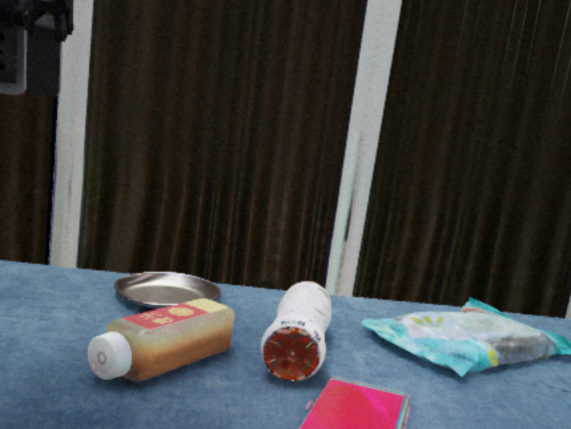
Operator: Give me the depth of the flat red rectangle seen at (383, 416).
Options: 51.4 centimeters | 94.7 centimeters
Robot: 51.4 centimeters
Operator: Give an estimate of the distance between the white bottle seen at (296, 333) and the orange bottle seen at (202, 321).
Options: 18.9 centimeters | 9.5 centimeters
Robot: 9.5 centimeters
Operator: distance from camera to the white bottle seen at (296, 333)?
Options: 29.1 centimeters | 56.0 centimeters
Robot: 56.0 centimeters
